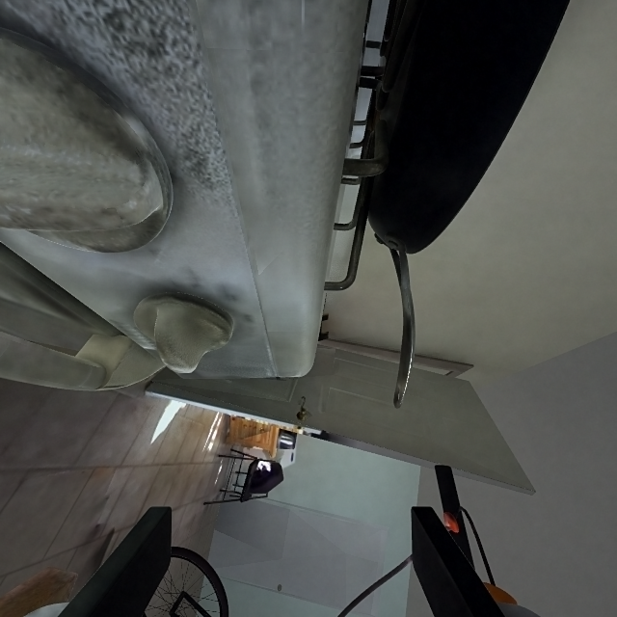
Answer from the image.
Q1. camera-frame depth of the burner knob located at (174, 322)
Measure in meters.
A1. 0.113 meters

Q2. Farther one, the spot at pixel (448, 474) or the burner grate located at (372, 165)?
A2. The spot at pixel (448, 474)

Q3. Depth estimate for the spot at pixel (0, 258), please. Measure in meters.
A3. 0.109 meters

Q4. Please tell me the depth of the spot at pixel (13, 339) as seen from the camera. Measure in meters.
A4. 0.110 meters

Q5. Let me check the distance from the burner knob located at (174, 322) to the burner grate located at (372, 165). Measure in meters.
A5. 0.127 meters

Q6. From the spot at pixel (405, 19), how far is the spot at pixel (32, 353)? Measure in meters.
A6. 0.248 meters

